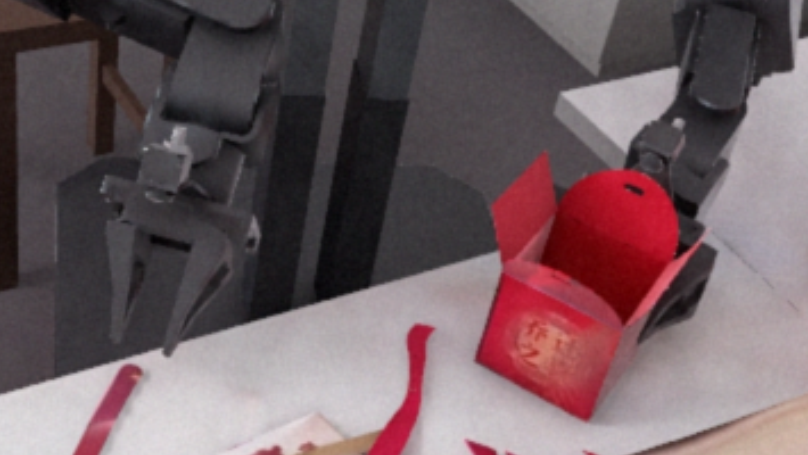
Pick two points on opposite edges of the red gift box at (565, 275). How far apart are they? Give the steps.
Physical size: about 17.4 cm
Edges: (506, 379), (627, 171)
Size in the image = sqrt((627 - 506)^2 + (379 - 171)^2) = 241 px
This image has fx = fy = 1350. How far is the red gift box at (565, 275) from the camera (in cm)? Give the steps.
Depth = focal length * physical size / size in the image = 1350 * 17.4 / 241 = 97.5 cm
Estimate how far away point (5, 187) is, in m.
1.877
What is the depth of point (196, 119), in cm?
91.8
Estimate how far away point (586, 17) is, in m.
2.711
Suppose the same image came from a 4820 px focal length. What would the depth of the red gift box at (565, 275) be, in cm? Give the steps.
Depth = focal length * physical size / size in the image = 4820 * 17.4 / 241 = 348.0 cm
